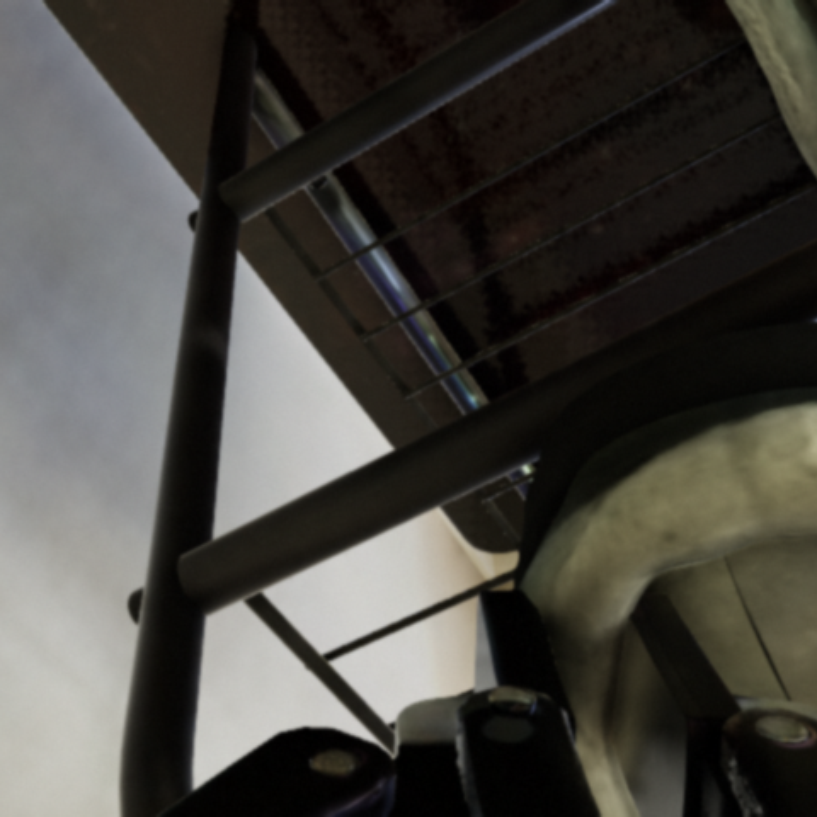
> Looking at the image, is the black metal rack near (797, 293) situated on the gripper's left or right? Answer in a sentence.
In this image, the black metal rack near (797, 293) sits on the gripper's right.
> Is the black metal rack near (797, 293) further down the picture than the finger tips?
No.
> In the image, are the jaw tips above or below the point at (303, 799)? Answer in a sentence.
In the image, the jaw tips are above the point at (303, 799).
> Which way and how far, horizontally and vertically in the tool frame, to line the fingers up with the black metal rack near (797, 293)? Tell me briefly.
Shift 5.0 centimetres right and 4.1 centimetres up.
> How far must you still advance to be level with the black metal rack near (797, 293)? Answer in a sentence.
For the fingertips to be even with the black metal rack near (797, 293), the arm must advance 6.5 centimetres.
